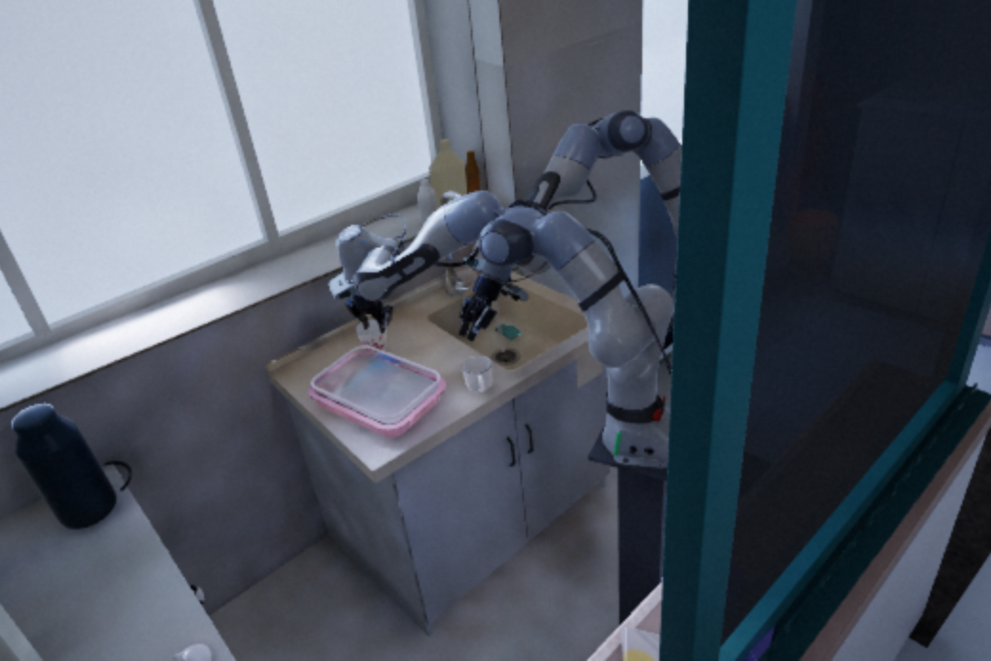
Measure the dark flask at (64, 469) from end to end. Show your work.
Actual span ~ 31.7 cm
Edges: (26, 408), (97, 521)
Span in pixels = sqrt((97 - 26)**2 + (521 - 408)**2) = 133 px
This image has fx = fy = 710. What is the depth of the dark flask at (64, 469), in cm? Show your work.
Distance from the camera = focal length * actual span / span in pixels = 710 * 31.7 / 133 = 169.2 cm
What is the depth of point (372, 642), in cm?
214.6
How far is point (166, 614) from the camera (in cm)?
146.0
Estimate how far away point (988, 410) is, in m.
1.660
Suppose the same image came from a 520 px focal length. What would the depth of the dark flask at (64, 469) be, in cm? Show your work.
Distance from the camera = focal length * actual span / span in pixels = 520 * 31.7 / 133 = 123.9 cm
